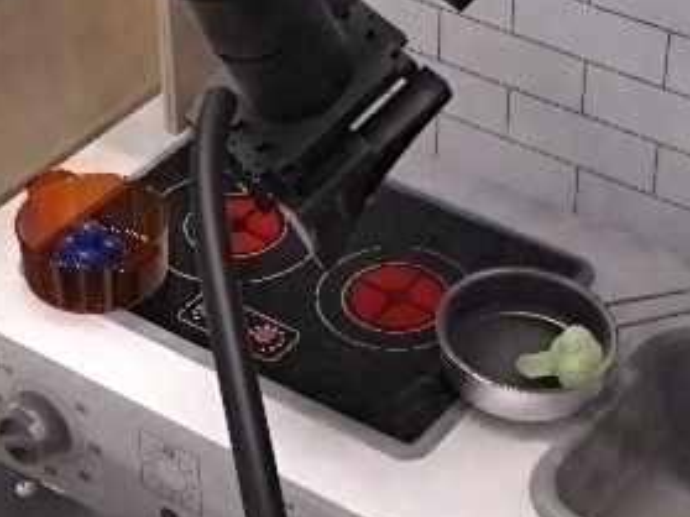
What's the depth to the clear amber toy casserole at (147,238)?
That's 47.6 inches.
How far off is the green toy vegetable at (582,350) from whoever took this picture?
Depth: 43.1 inches.
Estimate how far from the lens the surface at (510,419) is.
The camera is 43.3 inches from the surface at (510,419).
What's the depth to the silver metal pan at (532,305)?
The depth is 45.5 inches.
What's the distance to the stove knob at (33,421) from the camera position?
About 46.0 inches from the camera.
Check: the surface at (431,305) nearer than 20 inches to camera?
no
